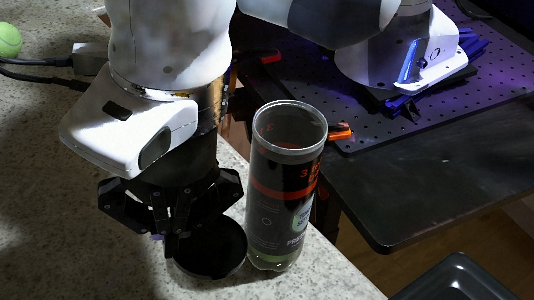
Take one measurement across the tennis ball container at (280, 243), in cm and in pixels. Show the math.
Actual size ≈ 7.1 cm
Edge pixels: (248, 182), (314, 188)
Size in pixels = √((314 − 248)² + (188 − 182)²) = 66 px
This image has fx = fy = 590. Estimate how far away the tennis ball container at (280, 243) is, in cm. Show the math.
Distance = focal length × actual size ÷ size in pixels = 590 × 7.1 ÷ 66 = 63.5 cm
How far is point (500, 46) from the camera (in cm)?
108.8
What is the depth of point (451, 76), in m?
0.96
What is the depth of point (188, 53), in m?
0.38
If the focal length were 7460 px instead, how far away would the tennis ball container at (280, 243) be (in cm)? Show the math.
Distance = focal length × actual size ÷ size in pixels = 7460 × 7.1 ÷ 66 = 802.5 cm
